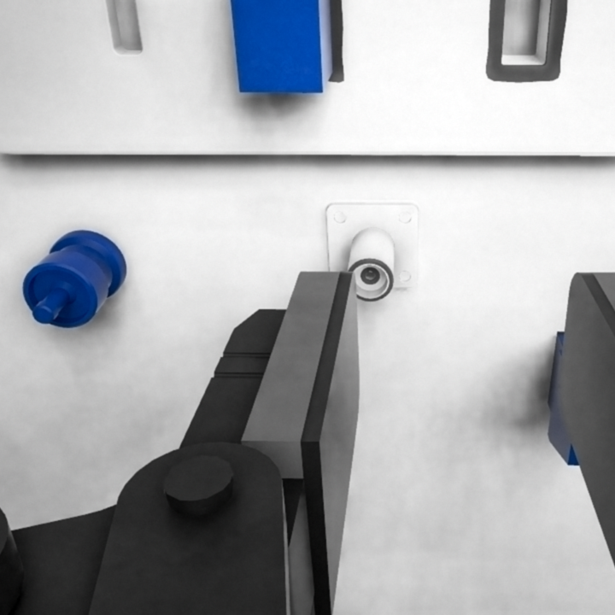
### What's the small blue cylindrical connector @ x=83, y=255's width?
1.3 centimeters.

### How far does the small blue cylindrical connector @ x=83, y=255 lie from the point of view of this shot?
13.5 centimeters.

